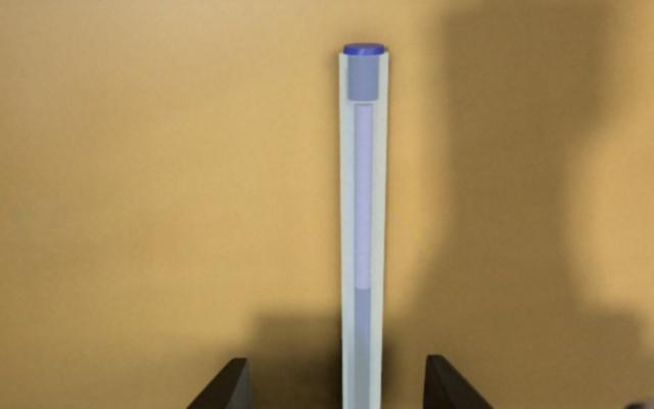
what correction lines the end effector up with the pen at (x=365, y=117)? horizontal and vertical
Shift it 0.4 cm right and 5.0 cm up.
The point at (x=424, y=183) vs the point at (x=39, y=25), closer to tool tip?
The point at (x=424, y=183) is closer.
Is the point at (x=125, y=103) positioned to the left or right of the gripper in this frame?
Left, that's it.
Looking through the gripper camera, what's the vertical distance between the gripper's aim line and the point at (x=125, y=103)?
Shift 5.0 cm up to line up.
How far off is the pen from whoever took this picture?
I'd say 9.5 cm.
